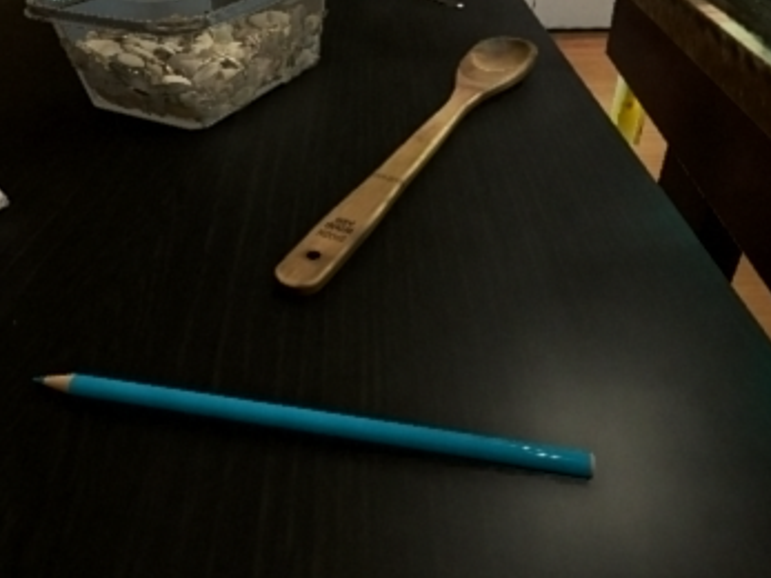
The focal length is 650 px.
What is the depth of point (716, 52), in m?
0.356
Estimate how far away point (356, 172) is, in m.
0.334
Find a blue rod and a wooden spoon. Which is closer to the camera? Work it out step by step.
Blue rod: pixel (385, 432), depth ≈ 18.9 cm
Wooden spoon: pixel (374, 198), depth ≈ 29.7 cm
Compare the depths: 18.9 < 29.7
Answer: blue rod
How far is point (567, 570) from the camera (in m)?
0.161
